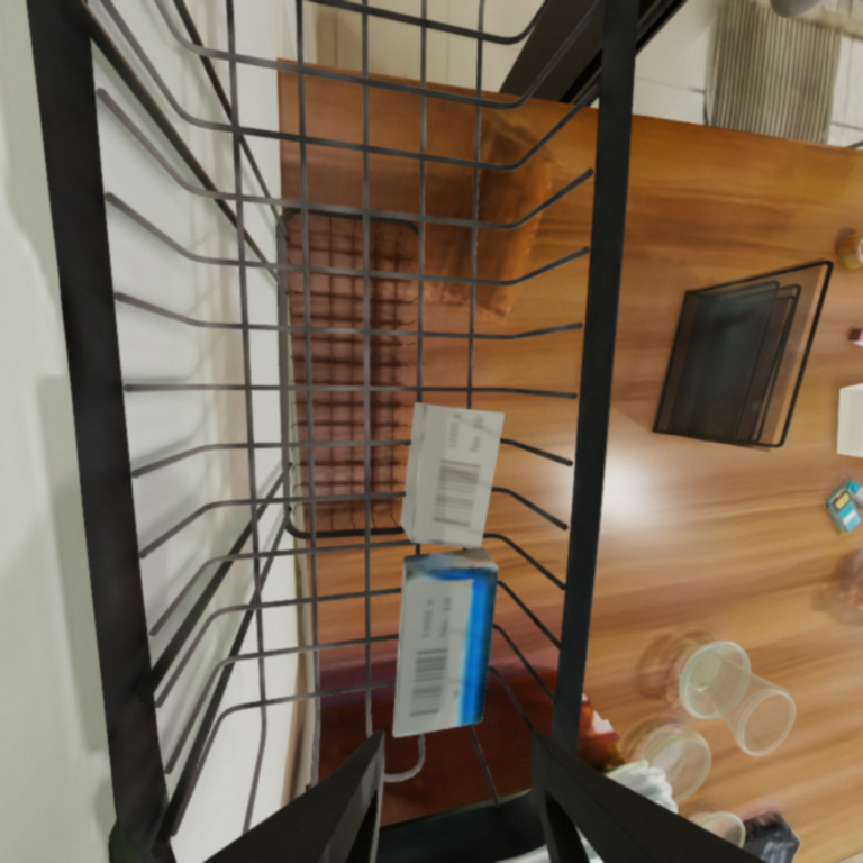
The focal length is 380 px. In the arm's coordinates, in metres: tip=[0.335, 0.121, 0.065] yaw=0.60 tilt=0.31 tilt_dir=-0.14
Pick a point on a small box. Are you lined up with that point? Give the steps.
Small box: at (451, 669)
Spot straight below the gripper: (434, 677)
Error right in the image ≈ 0.006 m
Error up in the image ≈ 0.002 m
Image right, in the arm's axes = (cos(yaw), sin(yaw)) = (cos(0.60), sin(0.60)) = (0.825, 0.565)
Image up, in the arm's axes = (-sin(yaw), cos(yaw)) = (-0.565, 0.825)
Move = error right × image right + error up × image up = 0.006 × (0.825, 0.565) + 0.002 × (-0.565, 0.825) = (0.004, 0.005) m
Goal = tip + move = (0.335, 0.121) + (0.004, 0.005) = (0.339, 0.126) m
Length of the move = √(0.004² + 0.005²) = 0.006 m
Lined up (within 0.02 m)? 0.006 < 0.02, so yes
